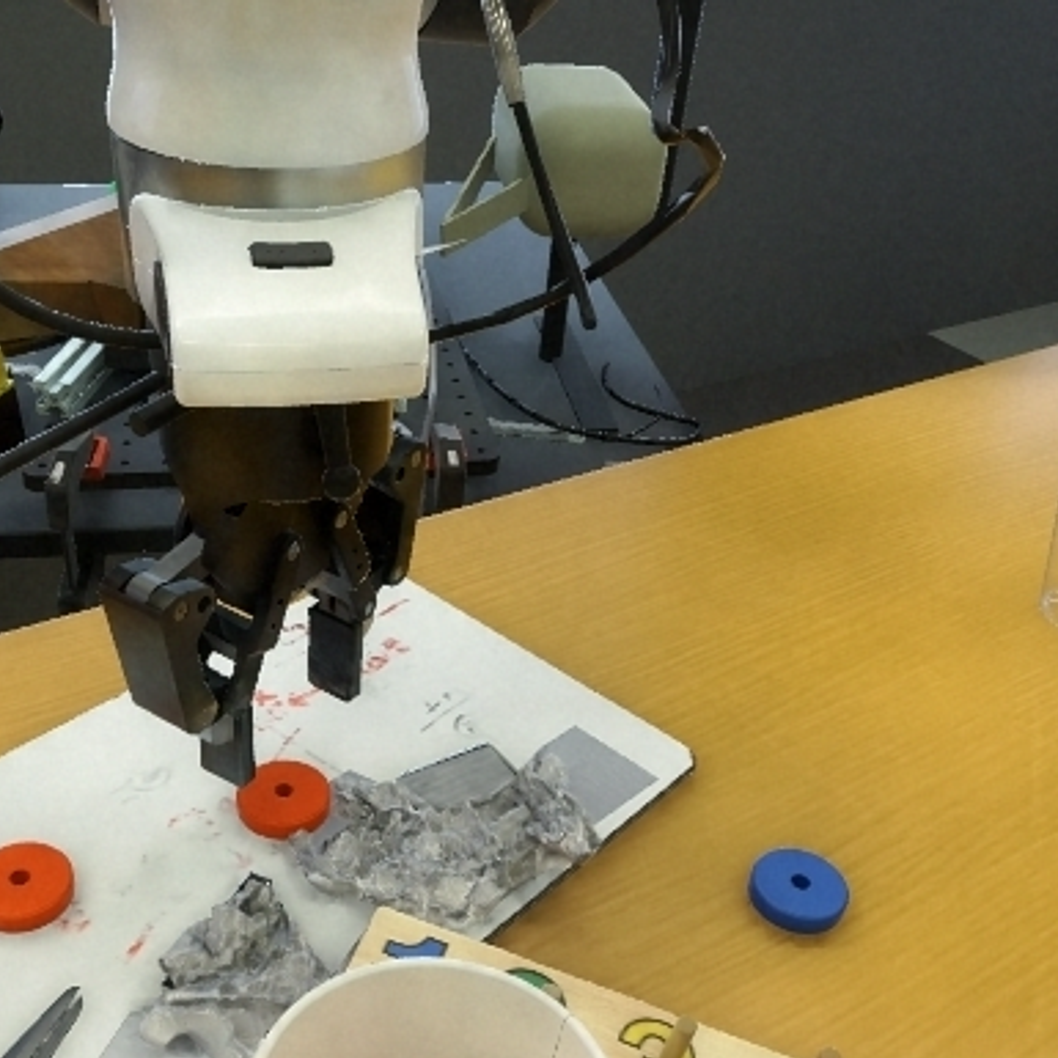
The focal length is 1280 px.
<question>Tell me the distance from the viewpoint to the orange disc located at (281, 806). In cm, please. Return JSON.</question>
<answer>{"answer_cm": 50.2}</answer>
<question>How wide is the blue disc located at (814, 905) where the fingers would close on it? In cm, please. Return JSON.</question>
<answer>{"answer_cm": 3.7}</answer>
